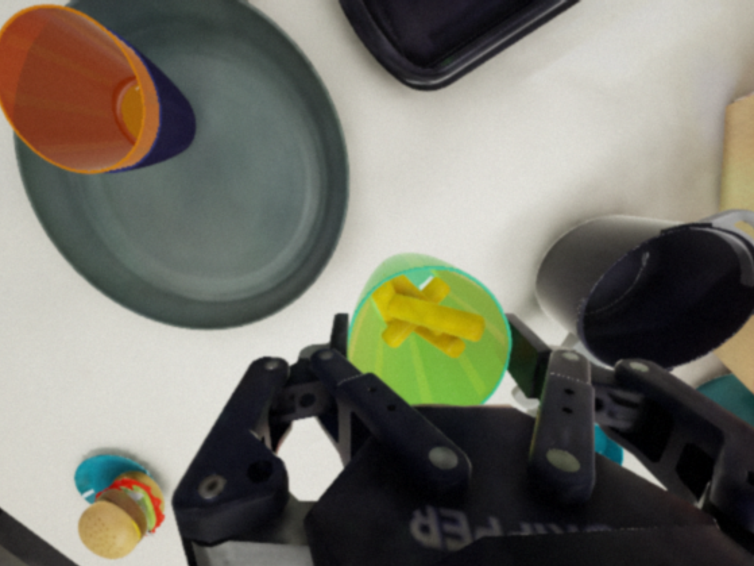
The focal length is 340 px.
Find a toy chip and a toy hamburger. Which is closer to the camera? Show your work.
Toy chip: pixel (470, 328), depth ≈ 16.0 cm
Toy hamburger: pixel (124, 509), depth ≈ 35.9 cm
Compare the depths: 16.0 < 35.9
Closer: toy chip
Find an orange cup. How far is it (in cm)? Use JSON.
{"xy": [103, 106], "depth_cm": 24.1}
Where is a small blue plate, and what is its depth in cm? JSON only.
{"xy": [92, 478], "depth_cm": 40.8}
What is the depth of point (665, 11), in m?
0.248
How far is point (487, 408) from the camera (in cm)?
10.0
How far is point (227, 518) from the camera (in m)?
0.070
